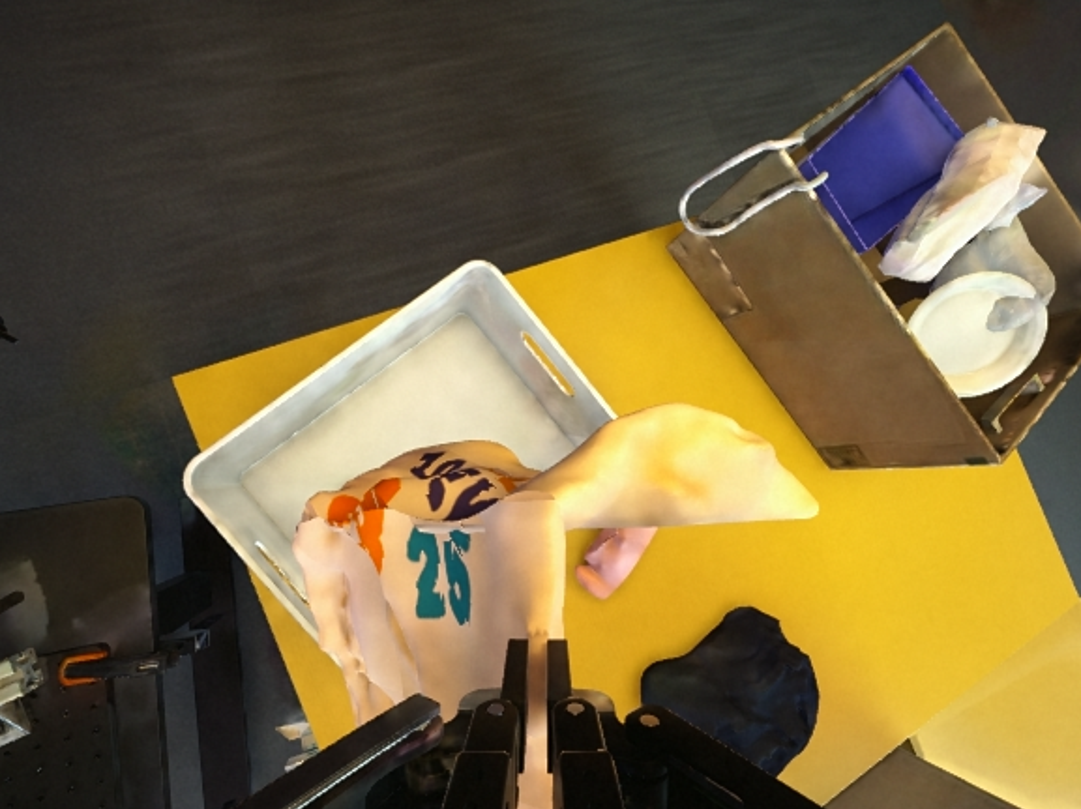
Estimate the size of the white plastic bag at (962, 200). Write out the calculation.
Physical size ≈ 22.3 cm
Endpoints: (908, 278), (1017, 123)
Size in pixels = sqrt((1017 - 908)^2 + (278 - 123)^2) = 189 px
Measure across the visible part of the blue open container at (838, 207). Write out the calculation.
Physical size ≈ 16.4 cm
Endpoints: (800, 134), (862, 252)
Size in pixels = sqrt((862 - 800)^2 + (252 - 134)^2) = 133 px
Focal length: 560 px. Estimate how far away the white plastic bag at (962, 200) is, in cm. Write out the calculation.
Distance = focal length * physical size / size in pixels = 560 * 22.3 / 189 = 66.1 cm
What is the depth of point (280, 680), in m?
1.298
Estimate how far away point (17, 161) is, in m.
1.285
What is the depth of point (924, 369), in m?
0.671
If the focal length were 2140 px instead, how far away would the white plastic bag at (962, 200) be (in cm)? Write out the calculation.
Distance = focal length * physical size / size in pixels = 2140 * 22.3 / 189 = 252.5 cm
